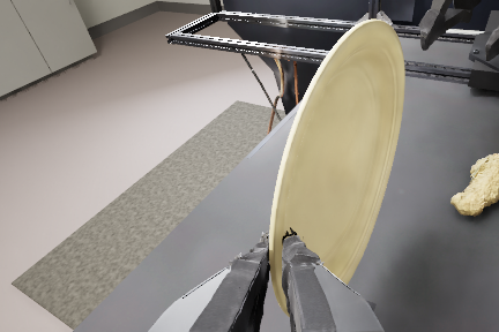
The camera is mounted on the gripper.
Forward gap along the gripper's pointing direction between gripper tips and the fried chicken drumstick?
18.2 centimetres or so.

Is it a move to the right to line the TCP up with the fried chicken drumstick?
yes

